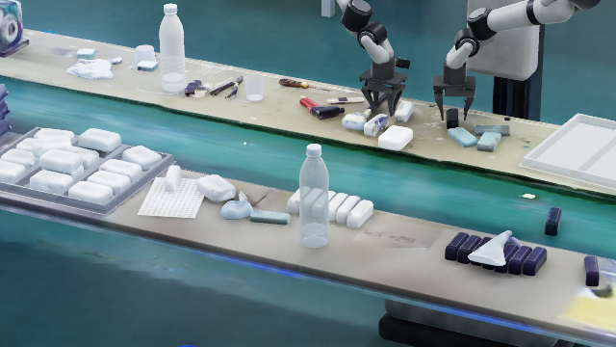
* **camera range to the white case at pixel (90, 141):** 4.04 m
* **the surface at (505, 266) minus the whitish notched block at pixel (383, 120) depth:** -0.66 m
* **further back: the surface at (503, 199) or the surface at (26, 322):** The surface at (26, 322)
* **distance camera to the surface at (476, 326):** 4.48 m
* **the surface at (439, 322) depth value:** 4.52 m
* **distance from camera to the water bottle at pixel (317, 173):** 3.60 m
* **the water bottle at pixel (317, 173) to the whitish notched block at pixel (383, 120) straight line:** 0.66 m
